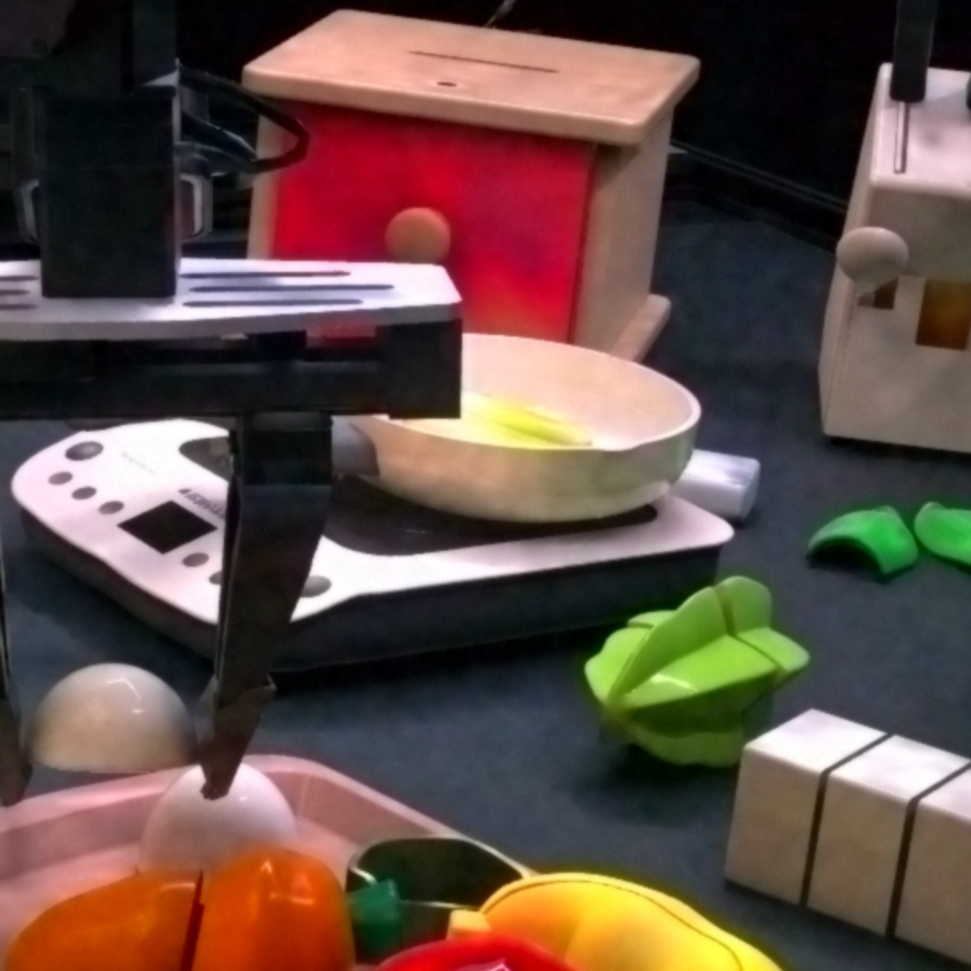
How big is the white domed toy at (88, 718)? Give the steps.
Real size ≈ 3.6 cm
Edges: (32, 718), (191, 718)
Size in pixels = 191 - 32 = 159 px
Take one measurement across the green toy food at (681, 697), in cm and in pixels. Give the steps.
Real size ≈ 4.7 cm
Edges: (625, 628), (735, 763)
Size in pixels = sqrt((735 - 625)^2 + (763 - 628)^2) = 174 px
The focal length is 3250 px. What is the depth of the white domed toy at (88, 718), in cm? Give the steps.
Depth = focal length * real size / size in pixels = 3250 * 3.6 / 159 = 73.6 cm
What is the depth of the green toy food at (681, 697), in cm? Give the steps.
Depth = focal length * real size / size in pixels = 3250 * 4.7 / 174 = 87.8 cm
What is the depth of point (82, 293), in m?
0.693
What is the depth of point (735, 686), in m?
0.863
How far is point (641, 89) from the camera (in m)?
1.222
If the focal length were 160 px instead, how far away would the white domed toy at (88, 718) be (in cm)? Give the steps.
Depth = focal length * real size / size in pixels = 160 * 3.6 / 159 = 3.6 cm
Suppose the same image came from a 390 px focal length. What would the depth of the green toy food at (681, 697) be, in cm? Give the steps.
Depth = focal length * real size / size in pixels = 390 * 4.7 / 174 = 10.5 cm
